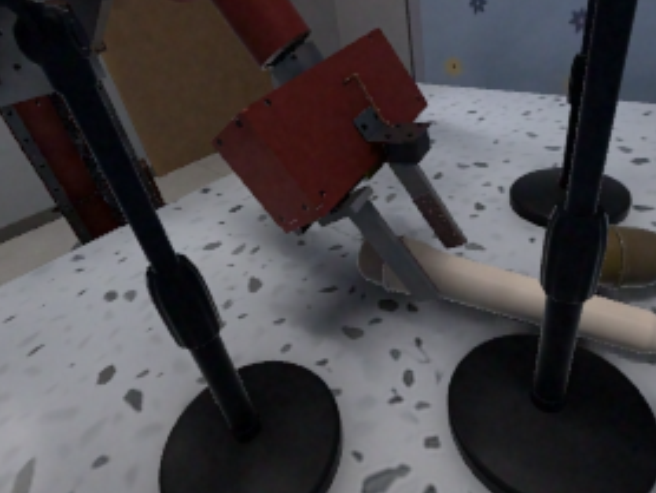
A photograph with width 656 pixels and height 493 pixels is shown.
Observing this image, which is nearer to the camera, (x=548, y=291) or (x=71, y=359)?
(x=548, y=291)

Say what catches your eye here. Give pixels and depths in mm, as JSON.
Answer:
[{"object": "black stand", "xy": [241, 458], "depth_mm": 250}]

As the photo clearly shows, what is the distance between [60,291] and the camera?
0.47 m

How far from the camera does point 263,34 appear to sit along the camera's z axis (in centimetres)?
25.1

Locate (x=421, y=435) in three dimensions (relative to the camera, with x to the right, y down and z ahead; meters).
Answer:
(0.059, 0.114, 0.259)

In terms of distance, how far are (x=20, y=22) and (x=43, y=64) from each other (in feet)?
0.04

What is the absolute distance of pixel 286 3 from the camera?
252 millimetres

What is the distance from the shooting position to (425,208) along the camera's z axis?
33.2 centimetres

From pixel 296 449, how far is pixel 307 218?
0.443ft

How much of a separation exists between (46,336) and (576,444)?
1.439 feet

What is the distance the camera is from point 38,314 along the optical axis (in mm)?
438

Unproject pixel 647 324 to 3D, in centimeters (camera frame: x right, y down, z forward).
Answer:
(20.6, 4.8, 25.5)

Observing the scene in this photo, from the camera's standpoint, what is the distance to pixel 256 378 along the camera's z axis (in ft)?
0.97

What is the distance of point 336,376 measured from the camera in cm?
30.6

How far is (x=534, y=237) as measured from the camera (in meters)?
0.39

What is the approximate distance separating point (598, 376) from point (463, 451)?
0.10m
